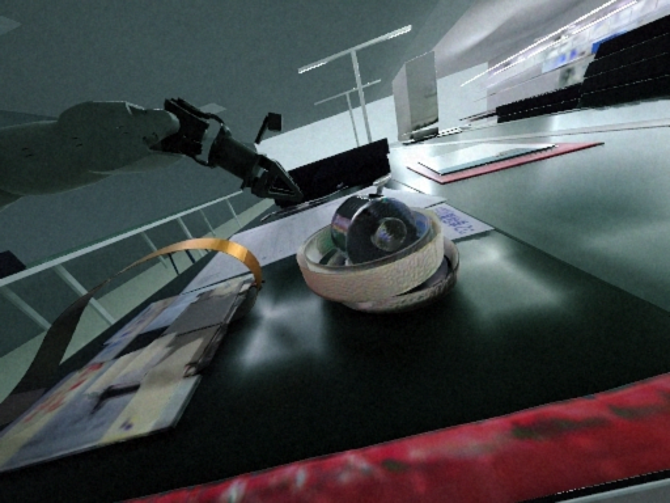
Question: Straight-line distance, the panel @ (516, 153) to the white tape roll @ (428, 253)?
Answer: about 36.2 cm

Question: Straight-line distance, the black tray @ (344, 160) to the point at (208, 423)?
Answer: about 47.1 cm

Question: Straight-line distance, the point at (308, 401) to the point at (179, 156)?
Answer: about 47.2 cm

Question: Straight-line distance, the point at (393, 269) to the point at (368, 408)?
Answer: about 5.3 cm

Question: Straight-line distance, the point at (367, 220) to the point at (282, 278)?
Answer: about 9.8 cm

